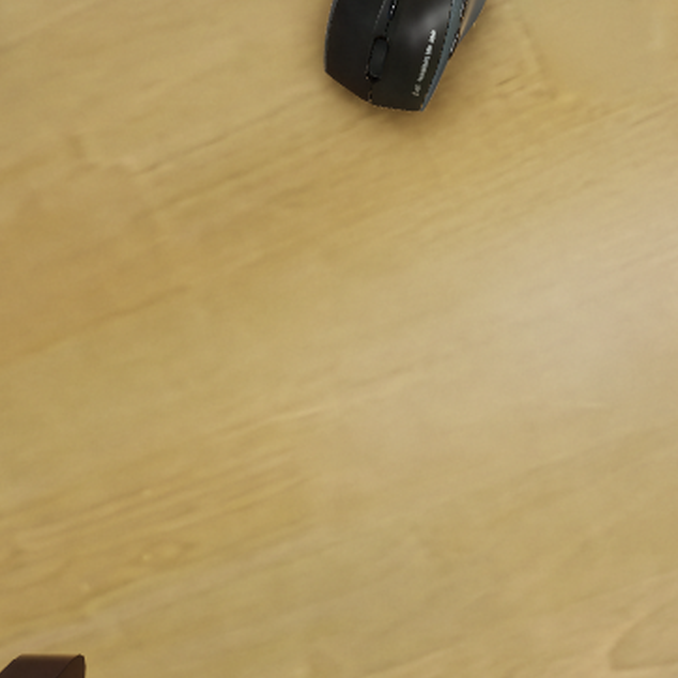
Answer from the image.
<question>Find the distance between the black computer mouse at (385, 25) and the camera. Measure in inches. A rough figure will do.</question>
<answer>8 inches</answer>
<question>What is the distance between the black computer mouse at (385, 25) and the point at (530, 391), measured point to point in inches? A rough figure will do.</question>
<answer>8 inches</answer>
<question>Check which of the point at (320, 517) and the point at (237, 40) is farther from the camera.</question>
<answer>The point at (320, 517)</answer>
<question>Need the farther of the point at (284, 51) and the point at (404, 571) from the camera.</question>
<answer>The point at (404, 571)</answer>
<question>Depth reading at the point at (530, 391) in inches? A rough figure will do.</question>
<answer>11 inches</answer>
